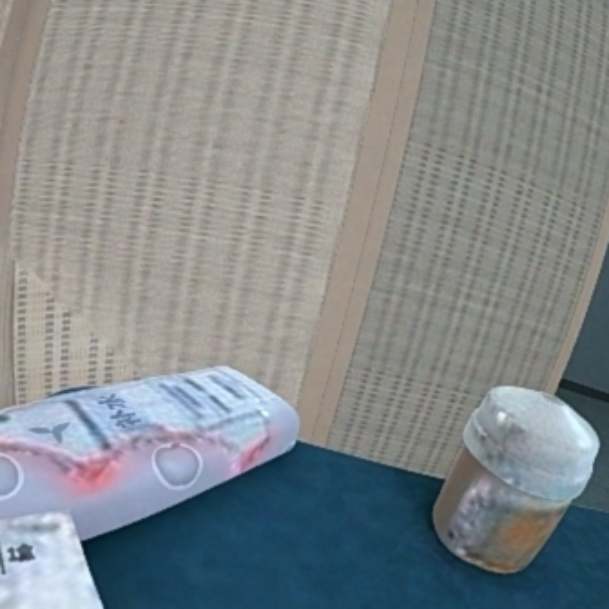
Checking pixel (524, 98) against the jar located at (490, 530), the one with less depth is the jar located at (490, 530).
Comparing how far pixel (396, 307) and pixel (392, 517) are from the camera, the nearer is pixel (392, 517).
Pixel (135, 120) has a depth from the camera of 0.63 m.
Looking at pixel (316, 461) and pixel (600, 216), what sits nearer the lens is pixel (316, 461).
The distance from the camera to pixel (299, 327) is 0.76 m.
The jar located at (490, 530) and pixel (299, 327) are 0.59 m apart.
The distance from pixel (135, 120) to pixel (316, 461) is 0.61 m.
